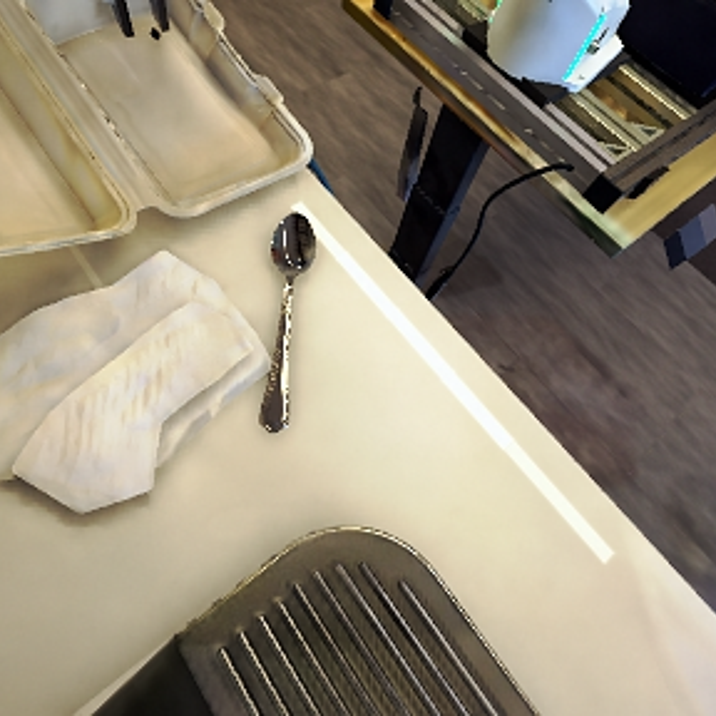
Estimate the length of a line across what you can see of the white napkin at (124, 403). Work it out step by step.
Real size ≈ 13.5 cm
Endpoints: (46, 305), (169, 460)
Apparent size = √((169 − 46)² + (460 − 305)²) = 198 px
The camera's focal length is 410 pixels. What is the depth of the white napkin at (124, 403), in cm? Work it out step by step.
Distance from the camera = focal length × real size ÷ apparent size = 410 × 13.5 ÷ 198 = 28.0 cm
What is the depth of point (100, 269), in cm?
30.0
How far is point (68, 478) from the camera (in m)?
0.23
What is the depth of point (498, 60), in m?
0.57
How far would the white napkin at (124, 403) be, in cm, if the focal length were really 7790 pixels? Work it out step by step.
Distance from the camera = focal length × real size ÷ apparent size = 7790 × 13.5 ÷ 198 = 531.1 cm
